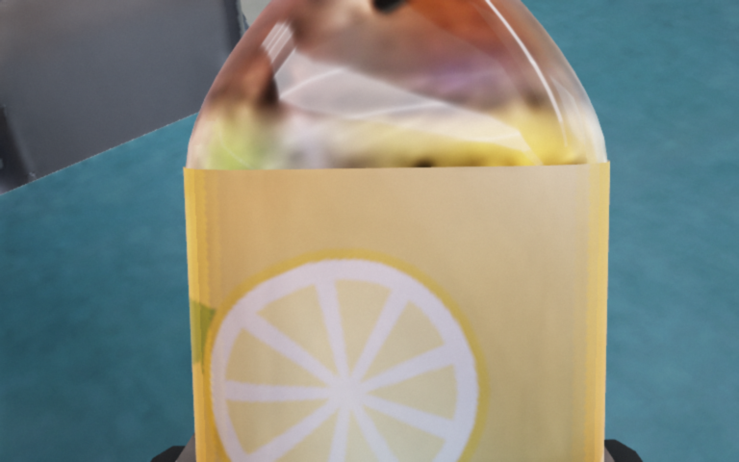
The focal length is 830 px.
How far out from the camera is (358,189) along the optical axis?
0.104 meters

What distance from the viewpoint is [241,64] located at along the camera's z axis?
110 mm

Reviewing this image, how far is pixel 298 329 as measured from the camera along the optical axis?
0.349 ft

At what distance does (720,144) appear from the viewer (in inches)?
15.78

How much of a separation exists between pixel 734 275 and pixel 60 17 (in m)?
0.421

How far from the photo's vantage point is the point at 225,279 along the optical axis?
0.107m

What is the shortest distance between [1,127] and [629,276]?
418 mm

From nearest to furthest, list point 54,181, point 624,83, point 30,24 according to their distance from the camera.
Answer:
point 54,181 → point 624,83 → point 30,24

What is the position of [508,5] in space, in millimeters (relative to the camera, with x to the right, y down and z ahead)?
(19, -31, 113)

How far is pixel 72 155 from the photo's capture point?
1.936 ft

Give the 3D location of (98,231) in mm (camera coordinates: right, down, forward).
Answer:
(-119, 0, 363)

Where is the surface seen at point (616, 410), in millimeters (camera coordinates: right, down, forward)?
(88, 64, 297)

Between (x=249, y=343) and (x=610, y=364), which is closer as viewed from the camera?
(x=249, y=343)

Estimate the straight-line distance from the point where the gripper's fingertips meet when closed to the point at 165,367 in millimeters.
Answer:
183

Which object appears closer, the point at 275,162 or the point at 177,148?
the point at 275,162

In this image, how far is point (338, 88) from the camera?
106 millimetres

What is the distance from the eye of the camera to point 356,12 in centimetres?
11.0

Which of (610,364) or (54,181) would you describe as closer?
(610,364)

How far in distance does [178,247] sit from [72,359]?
0.066 m

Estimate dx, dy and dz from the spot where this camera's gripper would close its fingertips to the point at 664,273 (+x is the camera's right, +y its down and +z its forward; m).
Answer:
(0.118, -0.026, 0.194)

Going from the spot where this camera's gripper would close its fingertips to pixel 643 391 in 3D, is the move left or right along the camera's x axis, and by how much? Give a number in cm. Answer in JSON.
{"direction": "right", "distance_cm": 9.6}

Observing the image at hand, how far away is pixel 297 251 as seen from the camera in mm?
105

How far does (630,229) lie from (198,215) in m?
0.286

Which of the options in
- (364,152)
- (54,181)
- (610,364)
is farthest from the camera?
(54,181)

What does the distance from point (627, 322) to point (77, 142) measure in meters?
0.416

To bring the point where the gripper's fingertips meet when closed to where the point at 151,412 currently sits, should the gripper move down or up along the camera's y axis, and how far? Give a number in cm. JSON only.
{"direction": "down", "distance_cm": 2.2}
